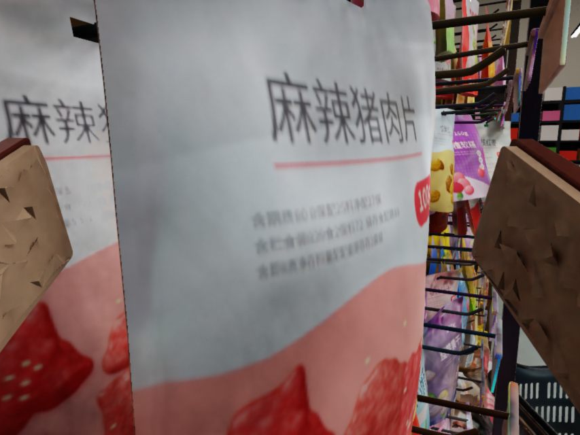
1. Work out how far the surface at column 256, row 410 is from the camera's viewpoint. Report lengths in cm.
9.0 cm
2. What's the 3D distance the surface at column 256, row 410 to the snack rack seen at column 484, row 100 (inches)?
22.5 in
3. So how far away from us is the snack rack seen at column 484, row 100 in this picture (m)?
0.554 m
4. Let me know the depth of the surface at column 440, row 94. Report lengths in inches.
27.2 in
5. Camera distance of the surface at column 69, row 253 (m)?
0.076 m
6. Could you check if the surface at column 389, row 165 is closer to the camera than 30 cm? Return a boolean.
true
